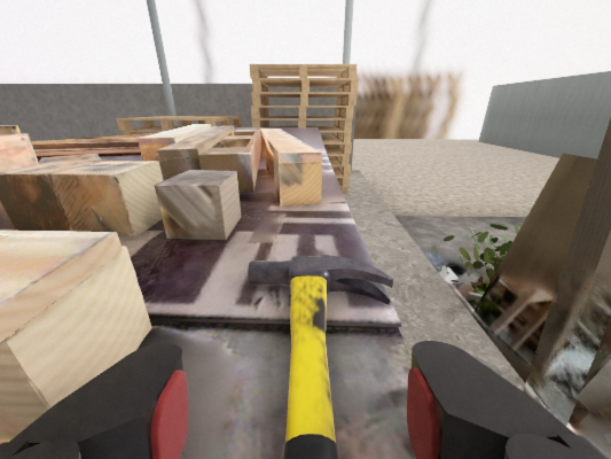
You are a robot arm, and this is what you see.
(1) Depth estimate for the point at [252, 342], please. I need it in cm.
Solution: Somewhere near 19.4 cm.
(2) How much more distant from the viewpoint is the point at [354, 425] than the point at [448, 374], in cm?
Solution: Estimated 3.7 cm.
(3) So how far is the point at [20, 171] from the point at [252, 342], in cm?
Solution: They're about 39.6 cm apart.
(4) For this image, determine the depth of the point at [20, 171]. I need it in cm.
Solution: The point at [20, 171] sits about 34.4 cm away.
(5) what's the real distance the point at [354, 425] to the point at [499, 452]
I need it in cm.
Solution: Around 8.0 cm, point to point.
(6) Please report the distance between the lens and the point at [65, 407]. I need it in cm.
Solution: Estimated at 9.1 cm.
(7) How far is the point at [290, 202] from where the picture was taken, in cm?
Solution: Estimated at 45.8 cm.
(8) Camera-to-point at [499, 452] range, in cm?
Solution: About 8.0 cm.
